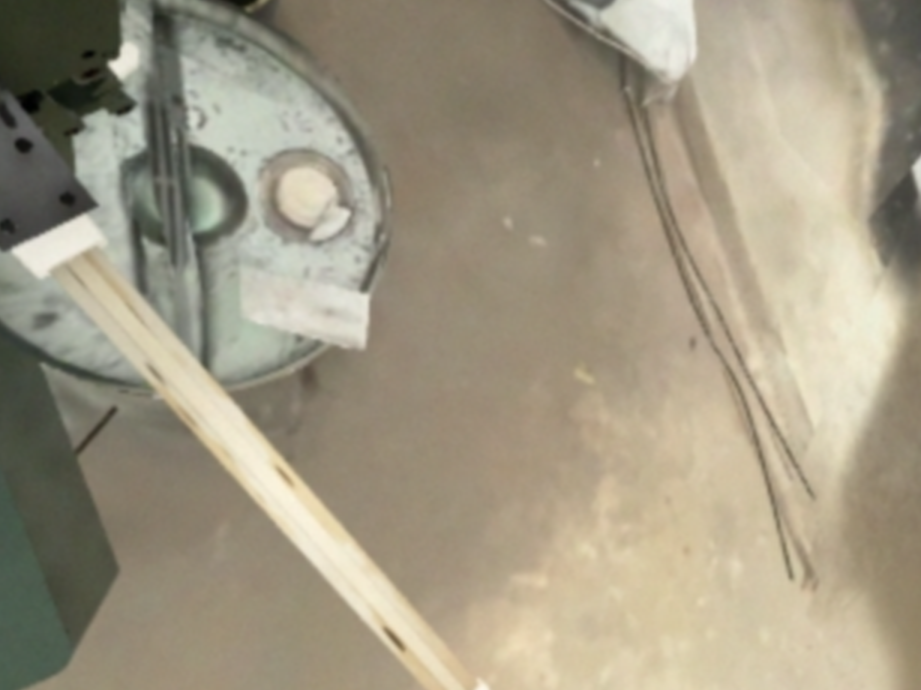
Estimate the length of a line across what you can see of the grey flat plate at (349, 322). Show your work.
Actual size ≈ 8.8 cm
Edge pixels: (240, 287), (366, 323)
Size in the image = sqrt((366 - 240)^2 + (323 - 287)^2) = 131 px
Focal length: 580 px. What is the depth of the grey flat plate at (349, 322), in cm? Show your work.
Depth = focal length * actual size / size in the image = 580 * 8.8 / 131 = 39.0 cm
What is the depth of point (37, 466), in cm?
43.9
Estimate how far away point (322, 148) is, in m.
0.451
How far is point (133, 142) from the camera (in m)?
0.389
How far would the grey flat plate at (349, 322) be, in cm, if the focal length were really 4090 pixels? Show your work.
Depth = focal length * actual size / size in the image = 4090 * 8.8 / 131 = 274.7 cm
